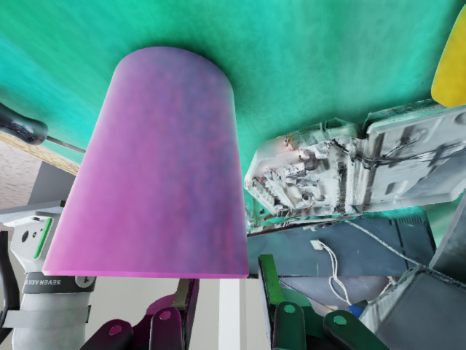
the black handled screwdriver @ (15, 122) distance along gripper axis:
0.082m
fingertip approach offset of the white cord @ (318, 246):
0.334m
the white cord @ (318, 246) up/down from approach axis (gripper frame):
down by 0.197m
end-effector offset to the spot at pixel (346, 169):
right by 0.134m, then up by 0.025m, then forward by 0.143m
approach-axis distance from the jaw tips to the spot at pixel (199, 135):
0.007m
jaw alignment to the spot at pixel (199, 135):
left by 0.016m, then up by 0.081m
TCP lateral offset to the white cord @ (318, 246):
right by 0.191m
